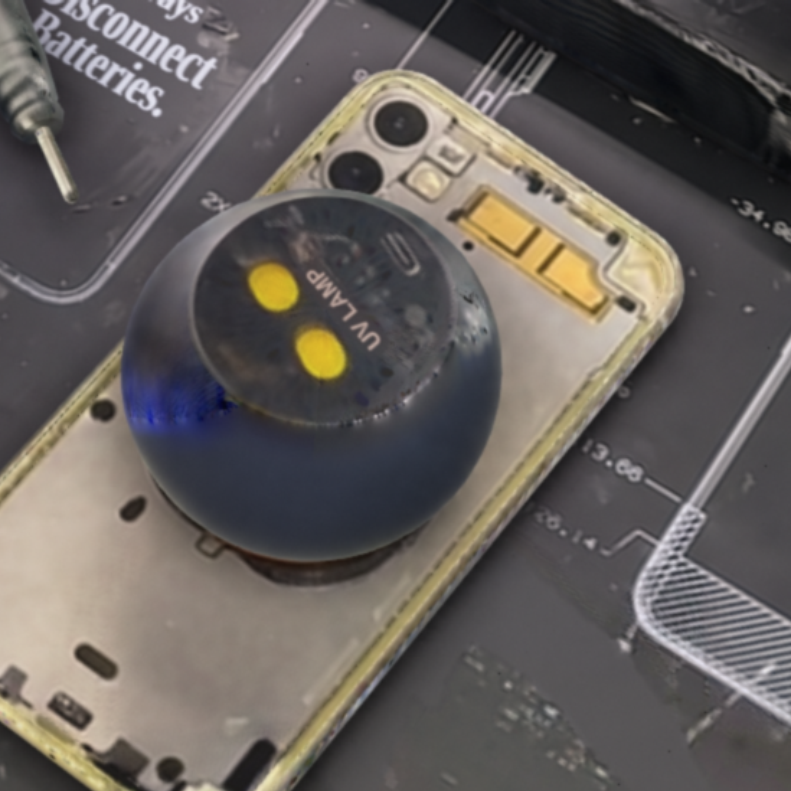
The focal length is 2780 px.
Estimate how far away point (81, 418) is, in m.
0.495
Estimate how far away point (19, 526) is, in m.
0.485
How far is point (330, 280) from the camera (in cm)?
45.2
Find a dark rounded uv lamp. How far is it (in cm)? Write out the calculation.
Location: (320, 372)
Endpoints: (121, 374), (502, 374)
Size in the image = 502 - 121 = 381 px
Physical size: about 6.3 cm
Distance = focal length * physical size / size in the image = 2780 * 6.3 / 381 = 46.0 cm
